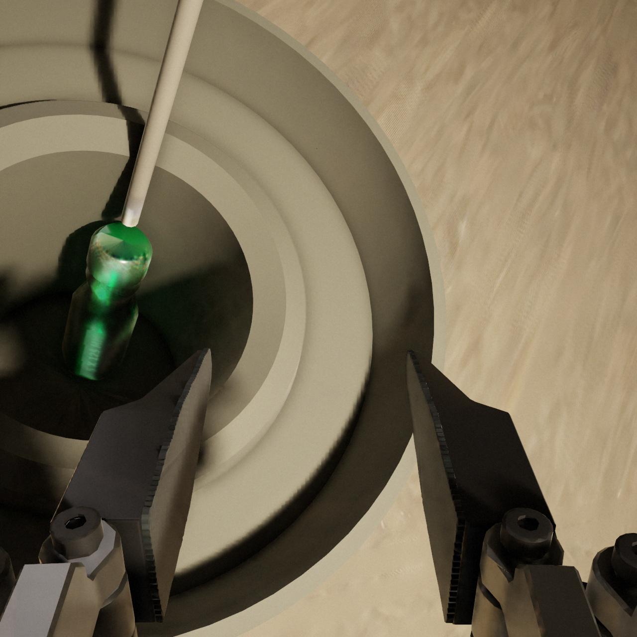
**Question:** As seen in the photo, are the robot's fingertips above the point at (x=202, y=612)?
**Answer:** Yes

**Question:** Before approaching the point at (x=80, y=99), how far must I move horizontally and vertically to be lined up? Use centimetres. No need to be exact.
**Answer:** 8 cm to the left, then 3 cm up

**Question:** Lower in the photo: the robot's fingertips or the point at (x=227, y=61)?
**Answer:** The robot's fingertips

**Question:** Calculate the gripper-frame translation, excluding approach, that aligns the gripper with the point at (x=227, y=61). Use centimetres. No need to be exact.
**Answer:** 3 cm to the left, then 4 cm up

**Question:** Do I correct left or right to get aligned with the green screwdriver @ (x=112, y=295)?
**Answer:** Left

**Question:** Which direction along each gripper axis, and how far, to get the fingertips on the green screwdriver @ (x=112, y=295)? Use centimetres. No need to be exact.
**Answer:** 7 cm to the left, then 4 cm down, then 11 cm forward

